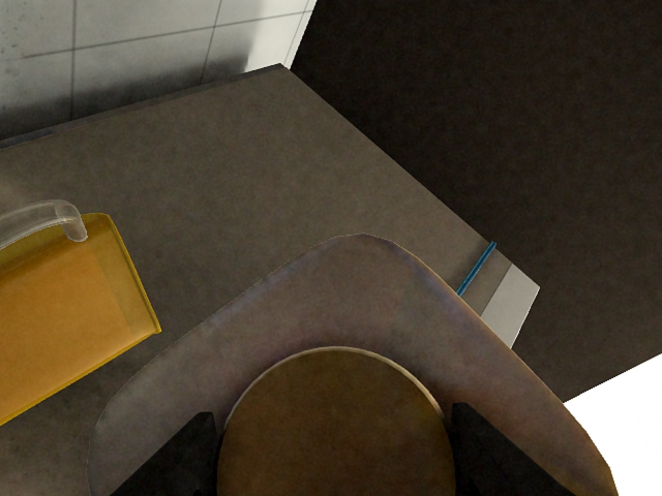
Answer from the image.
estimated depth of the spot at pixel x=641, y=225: 986 millimeters
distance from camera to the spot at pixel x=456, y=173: 1162 millimeters
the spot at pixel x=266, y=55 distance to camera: 1161 millimeters
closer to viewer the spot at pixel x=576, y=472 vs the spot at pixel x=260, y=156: The spot at pixel x=576, y=472
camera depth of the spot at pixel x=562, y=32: 912 millimeters
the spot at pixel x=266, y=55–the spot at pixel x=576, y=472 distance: 1193 millimeters
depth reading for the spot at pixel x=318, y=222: 806 millimeters
